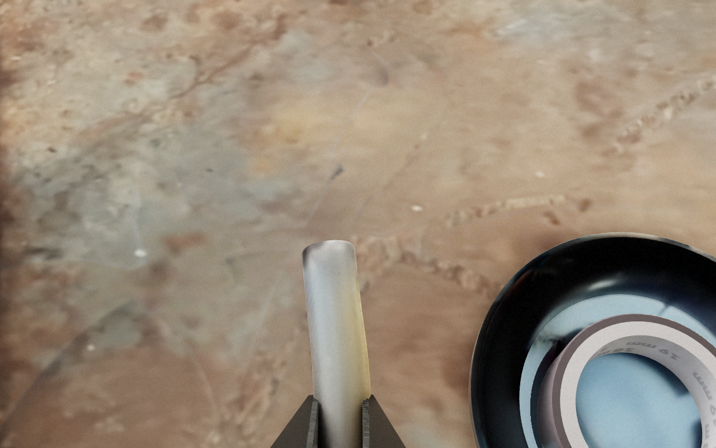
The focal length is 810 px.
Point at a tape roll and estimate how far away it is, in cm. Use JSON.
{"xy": [696, 369], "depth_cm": 22.5}
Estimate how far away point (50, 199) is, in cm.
25.9
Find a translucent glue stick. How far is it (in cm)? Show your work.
Position in the image: (329, 325)
Edge pixels: (310, 347), (366, 342)
Size in pixels = sqrt((366 - 310)**2 + (347 - 342)**2) = 56 px
Real size ~ 1.2 cm
Depth = focal length * real size / size in pixels = 810 * 1.2 / 56 = 17.4 cm
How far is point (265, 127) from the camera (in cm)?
27.0
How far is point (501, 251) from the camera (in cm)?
25.4
